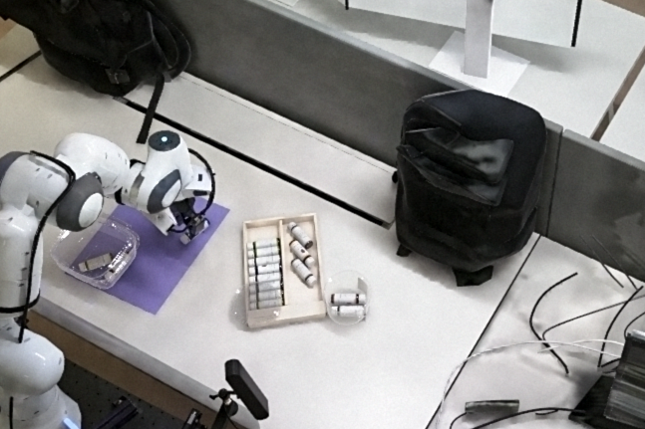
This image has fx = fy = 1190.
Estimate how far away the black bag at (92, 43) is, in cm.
302.2
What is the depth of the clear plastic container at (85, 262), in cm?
290.0
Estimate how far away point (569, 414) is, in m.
2.626
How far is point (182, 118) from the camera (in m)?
3.141
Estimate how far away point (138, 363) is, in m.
2.698
